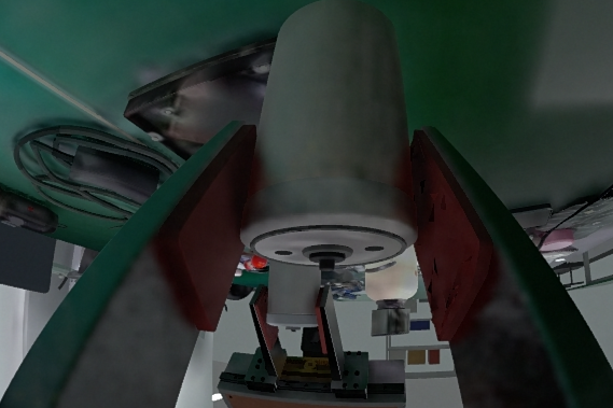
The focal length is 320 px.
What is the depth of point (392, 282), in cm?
40.9
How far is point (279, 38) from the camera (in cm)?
7.2
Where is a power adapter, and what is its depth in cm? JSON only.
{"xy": [139, 182], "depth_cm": 23.0}
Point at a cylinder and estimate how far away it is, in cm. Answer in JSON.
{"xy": [328, 81], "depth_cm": 5.7}
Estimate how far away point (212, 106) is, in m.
0.152
